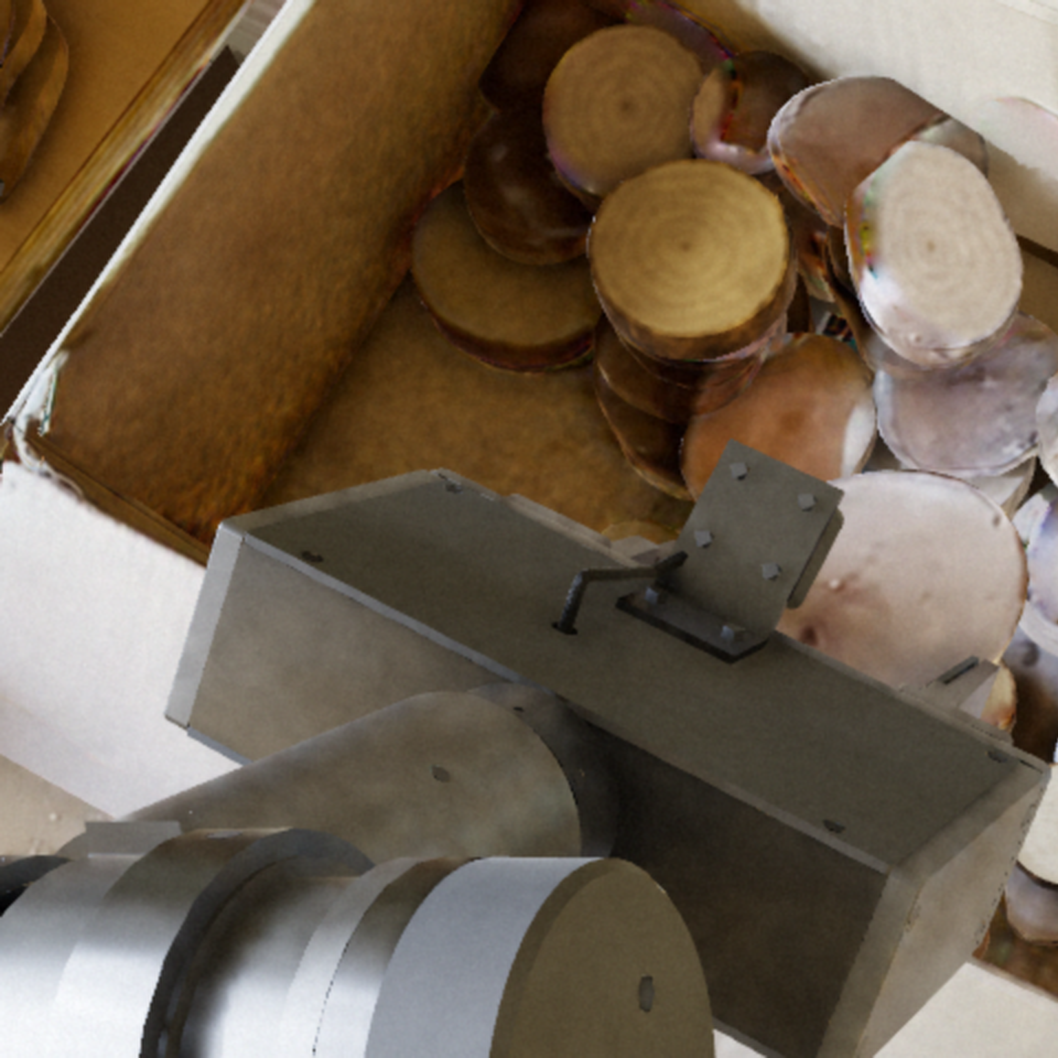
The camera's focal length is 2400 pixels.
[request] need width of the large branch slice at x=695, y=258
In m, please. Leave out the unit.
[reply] 0.062
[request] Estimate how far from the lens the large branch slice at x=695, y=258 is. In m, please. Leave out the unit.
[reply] 0.729
